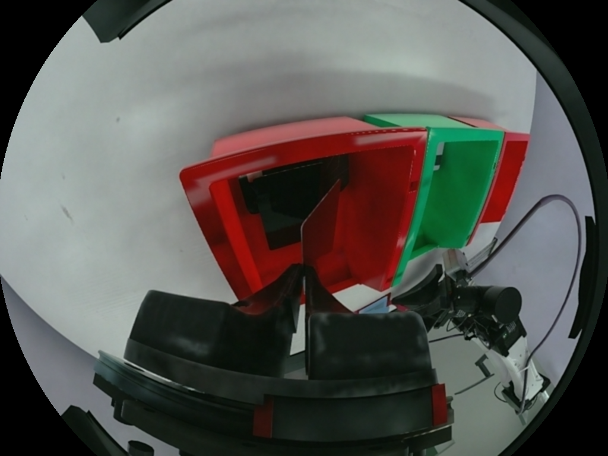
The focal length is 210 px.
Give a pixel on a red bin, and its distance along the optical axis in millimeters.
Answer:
(510, 160), 181 millimeters

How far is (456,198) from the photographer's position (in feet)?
0.629

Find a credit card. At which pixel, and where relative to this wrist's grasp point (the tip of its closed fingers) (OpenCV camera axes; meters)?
(317,240), offset (0.009, -0.015, 0.005)

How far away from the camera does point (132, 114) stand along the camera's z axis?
0.097 m

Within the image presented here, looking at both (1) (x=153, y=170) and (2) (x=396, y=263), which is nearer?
(1) (x=153, y=170)

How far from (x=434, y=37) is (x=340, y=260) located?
269 mm

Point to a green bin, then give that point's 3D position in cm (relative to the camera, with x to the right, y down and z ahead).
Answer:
(468, 155), at (16.4, -7.2, 15.9)

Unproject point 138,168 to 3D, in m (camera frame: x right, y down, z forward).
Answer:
(-0.123, -0.044, 0.119)

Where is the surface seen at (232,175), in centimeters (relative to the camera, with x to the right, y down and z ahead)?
(-2.7, -2.0, 7.6)

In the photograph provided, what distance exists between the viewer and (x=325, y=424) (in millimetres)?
21

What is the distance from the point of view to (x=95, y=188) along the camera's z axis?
109mm

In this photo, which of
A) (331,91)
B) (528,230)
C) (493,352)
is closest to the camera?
(331,91)

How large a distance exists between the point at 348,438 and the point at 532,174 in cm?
75.6

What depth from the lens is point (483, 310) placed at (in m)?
0.234

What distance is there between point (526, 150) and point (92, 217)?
1.588 feet

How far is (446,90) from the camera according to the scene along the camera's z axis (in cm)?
16.1

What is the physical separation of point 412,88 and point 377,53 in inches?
2.01

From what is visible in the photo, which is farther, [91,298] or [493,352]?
[493,352]

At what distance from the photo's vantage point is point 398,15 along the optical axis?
10.3cm

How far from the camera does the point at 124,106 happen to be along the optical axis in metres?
0.091
